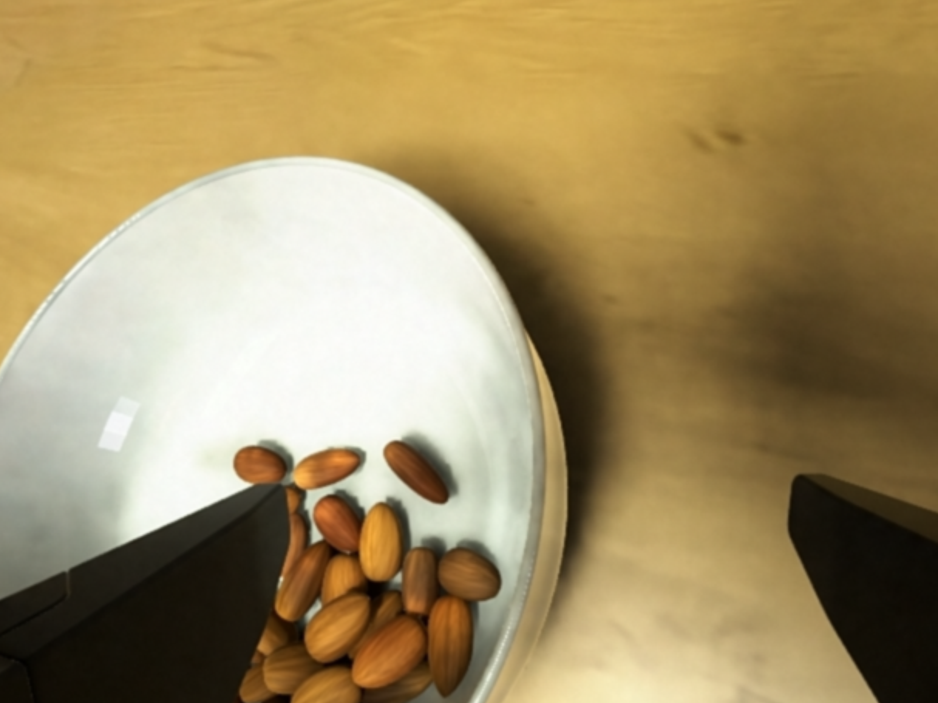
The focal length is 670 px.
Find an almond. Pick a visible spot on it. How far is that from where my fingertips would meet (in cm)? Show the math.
Where the fingertips would meet: pixel (538, 512), depth: about 10.5 cm
Almond: pixel (384, 566), depth: about 19.6 cm
Forward = object depth - fingertip depth = 19.6 - 10.5 = 9.1 cm
Right of the fingertips: about -3.8 cm
Down from the fingertips: about 3.9 cm
Distance = sqrt(forward^2 + right^2 + down^2) = sqrt(9.1^2 + (-3.8)^2 + 3.9^2) = 10.6 cm
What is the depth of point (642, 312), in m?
0.21
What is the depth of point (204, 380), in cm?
24.3
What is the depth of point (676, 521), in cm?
18.7
